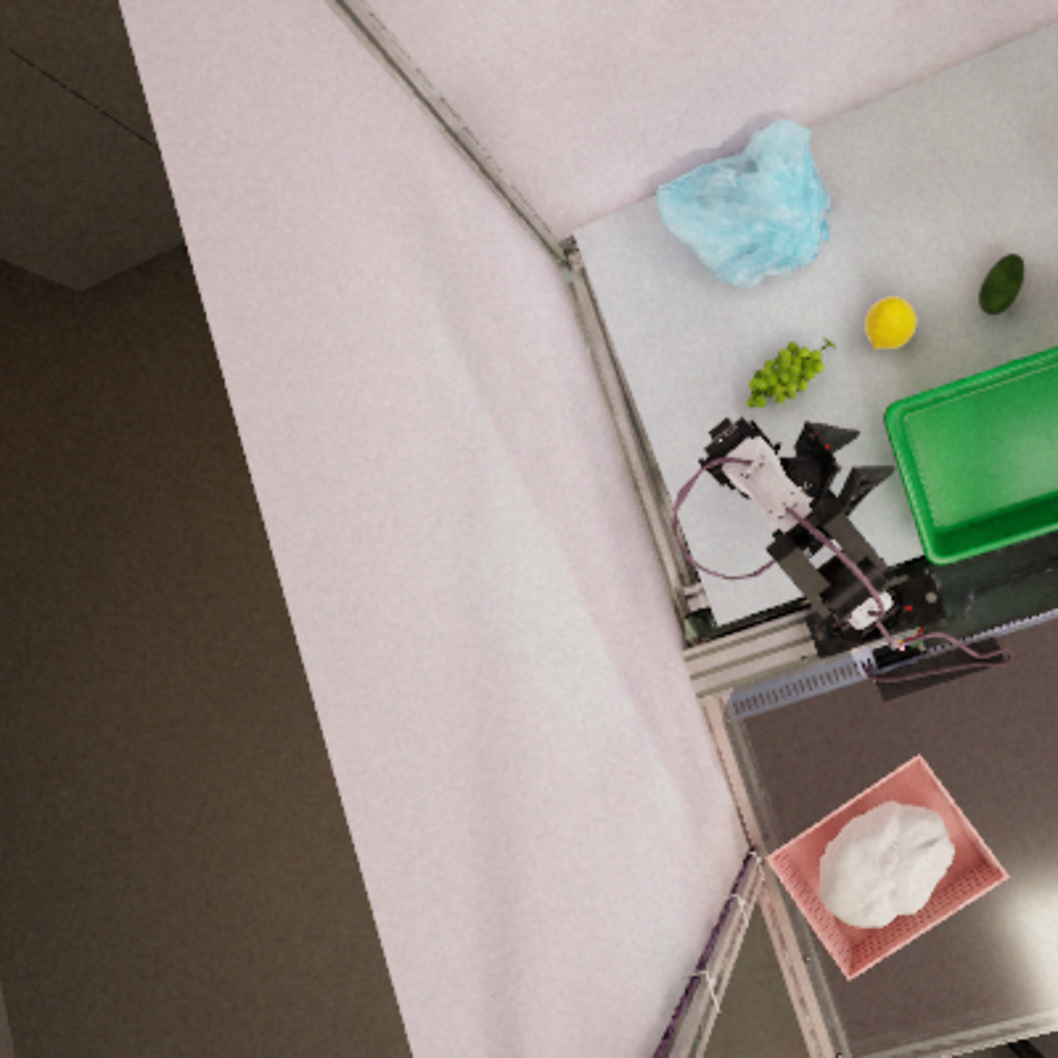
Exceeds 0.1 m in width: the blue plastic bag at (744,197)?
=> Yes
Along its longest axis, how long is the white bag at (874,866) in metres? No need to be exact. Just the number.
=> 0.2
